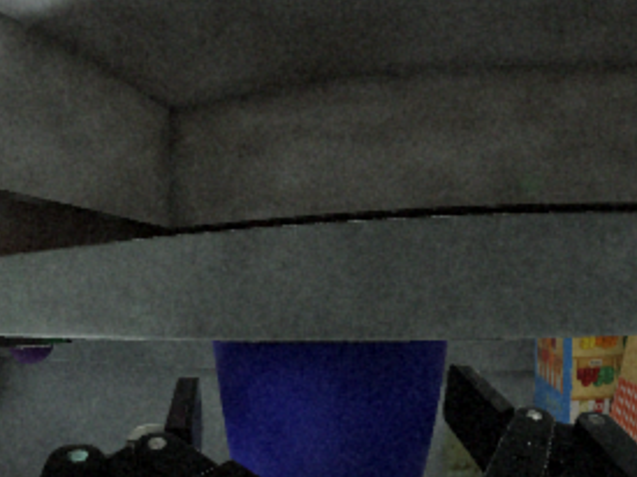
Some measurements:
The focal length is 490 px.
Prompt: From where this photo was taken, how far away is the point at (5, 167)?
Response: Roughly 195 mm.

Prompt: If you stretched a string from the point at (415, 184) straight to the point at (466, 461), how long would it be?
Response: approx 553 mm

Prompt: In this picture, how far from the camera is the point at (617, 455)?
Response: 99 mm from the camera.

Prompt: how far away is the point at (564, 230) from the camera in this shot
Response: Somewhere near 103 mm.

